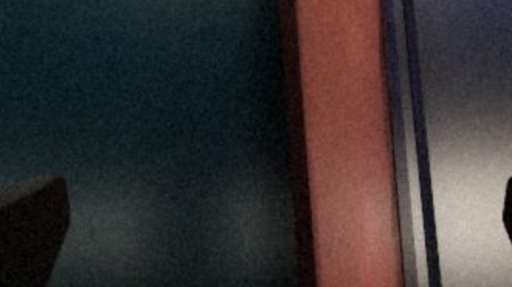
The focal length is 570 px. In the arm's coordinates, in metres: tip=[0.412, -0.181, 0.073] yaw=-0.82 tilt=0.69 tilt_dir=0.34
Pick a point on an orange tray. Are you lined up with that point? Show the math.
Orange tray: pixel (329, 107)
Going straight down, the gripper lands at: (186, 248)
Error right in the picture ~ 0.051 m
Error up in the picture ~ 0.056 m
Picture right, in the arm's axes = (cos(yaw), sin(yaw)) = (cos(-0.82), sin(-0.82)) = (0.682, -0.731)
Picture up, in the arm's axes = (-sin(yaw), cos(yaw)) = (0.731, 0.682)
Move = error right * picture right + error up * picture up = 0.051 * (0.682, -0.731) + 0.056 * (0.731, 0.682) = (0.076, 0.001) m
New position = tip + move = (0.412, -0.181) + (0.076, 0.001) = (0.488, -0.180) m
Length of the move = sqrt(0.076**2 + 0.001**2) = 0.076 m
Lined up (within 0.02 m)? 0.076 >= 0.02, so no
